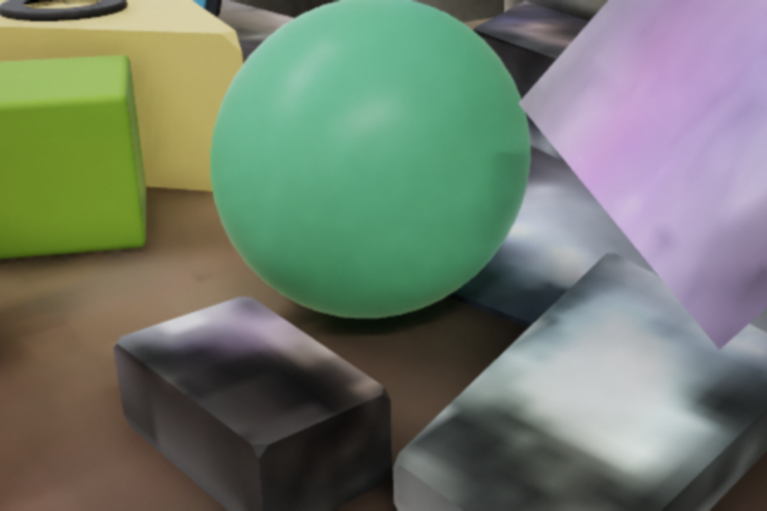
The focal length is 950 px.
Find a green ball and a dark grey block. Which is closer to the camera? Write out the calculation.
Green ball: at (344, 185), depth: about 19.5 cm
Dark grey block: at (283, 393), depth: about 17.3 cm
Compare the depths: 17.3 < 19.5
Answer: dark grey block
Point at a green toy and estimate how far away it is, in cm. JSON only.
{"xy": [75, 195], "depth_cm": 27.1}
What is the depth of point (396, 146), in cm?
19.5
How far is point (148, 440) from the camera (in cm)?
19.4
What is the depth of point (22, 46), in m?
0.318
